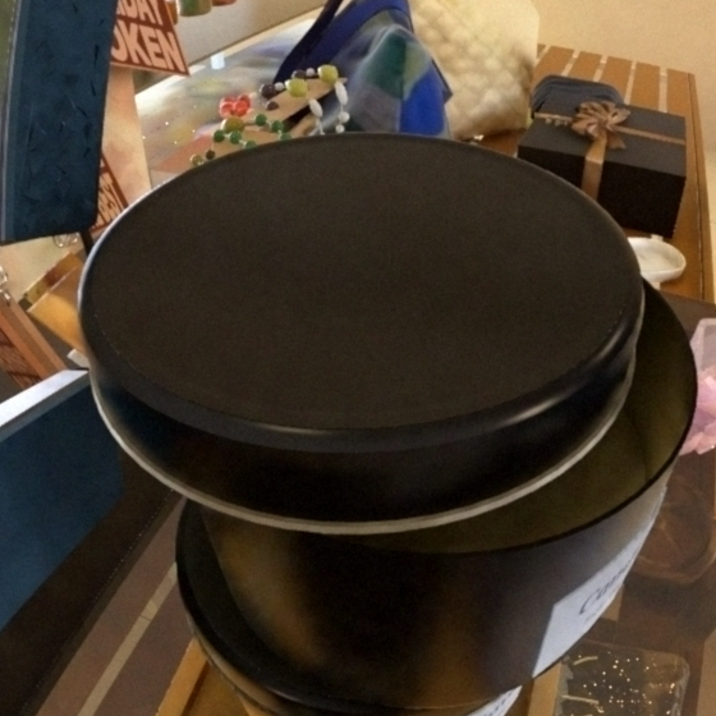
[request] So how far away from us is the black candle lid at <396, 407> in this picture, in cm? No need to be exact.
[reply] 5 cm
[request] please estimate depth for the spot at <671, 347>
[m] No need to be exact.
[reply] 0.08 m
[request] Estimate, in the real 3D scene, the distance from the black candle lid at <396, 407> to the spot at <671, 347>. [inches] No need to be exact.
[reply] 2 in
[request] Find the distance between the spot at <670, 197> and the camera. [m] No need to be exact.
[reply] 0.90 m
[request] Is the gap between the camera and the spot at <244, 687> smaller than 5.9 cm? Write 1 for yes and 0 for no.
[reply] 0
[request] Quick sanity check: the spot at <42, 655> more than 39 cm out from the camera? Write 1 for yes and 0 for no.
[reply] 0
